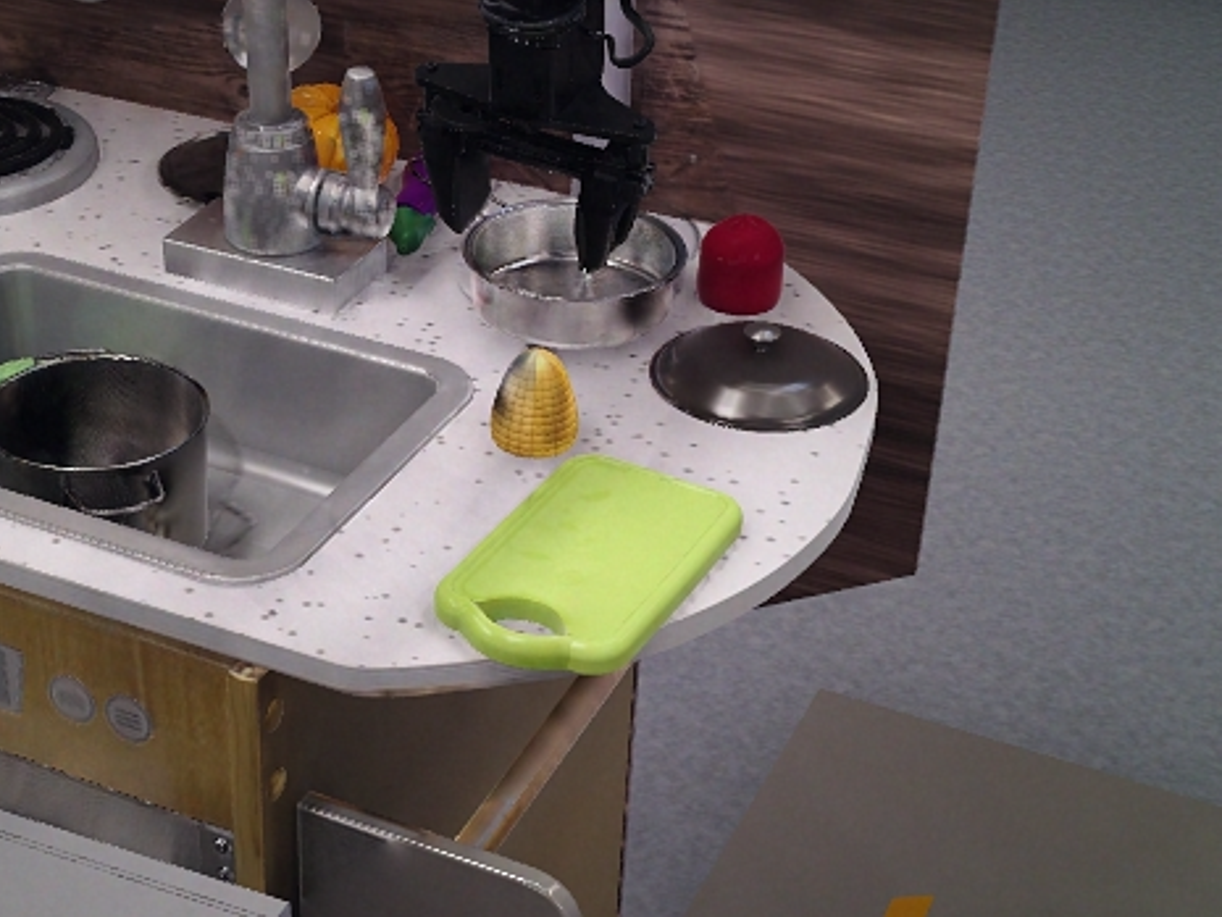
Query: The green cutting board seen at (579, 576) or the faucet handle: which one is nearer the camera?
Result: the green cutting board
Query: The yellow corn seen at (534, 387): how wide (cm)?
Result: around 3.2 centimetres
Query: Estimate the physical length of the metal lid seen at (768, 398) from the picture. [cm]
Result: around 9.3 centimetres
